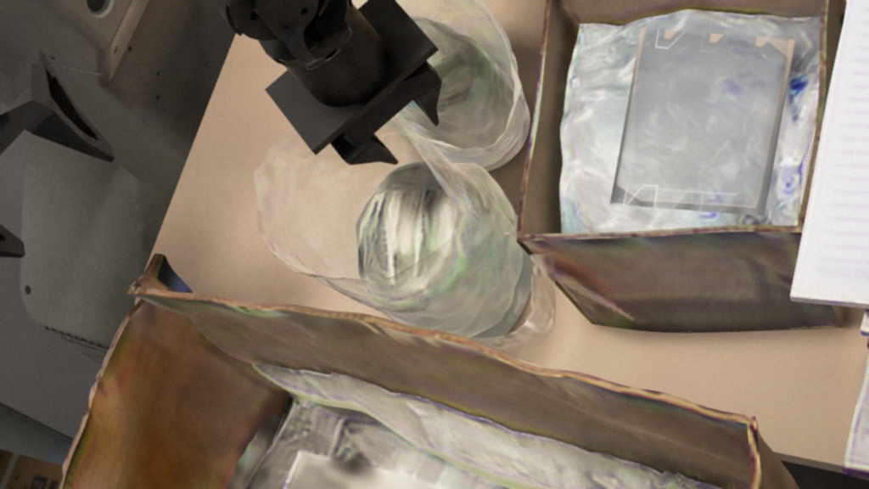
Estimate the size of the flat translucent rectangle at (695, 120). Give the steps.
True span: about 10.0 cm
Edge pixels: (626, 109), (778, 135)
Apparent span = sqrt((778 - 626)^2 + (135 - 109)^2) = 154 px
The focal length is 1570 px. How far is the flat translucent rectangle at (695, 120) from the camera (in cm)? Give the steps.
Depth = focal length * true span / apparent span = 1570 * 10.0 / 154 = 101.9 cm
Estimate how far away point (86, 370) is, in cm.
205.8
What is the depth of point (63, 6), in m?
1.203
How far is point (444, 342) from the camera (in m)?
0.985
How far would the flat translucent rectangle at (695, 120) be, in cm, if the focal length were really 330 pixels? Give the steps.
Depth = focal length * true span / apparent span = 330 * 10.0 / 154 = 21.4 cm
